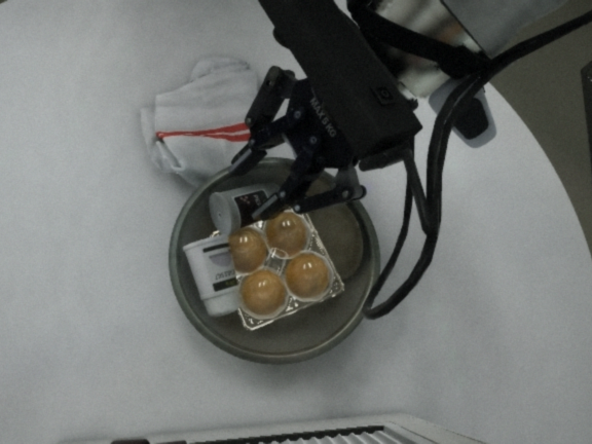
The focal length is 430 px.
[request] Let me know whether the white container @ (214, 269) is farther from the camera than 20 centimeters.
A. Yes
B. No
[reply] A
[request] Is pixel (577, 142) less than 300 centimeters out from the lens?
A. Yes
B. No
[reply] A
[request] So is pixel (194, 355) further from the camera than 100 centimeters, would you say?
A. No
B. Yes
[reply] A
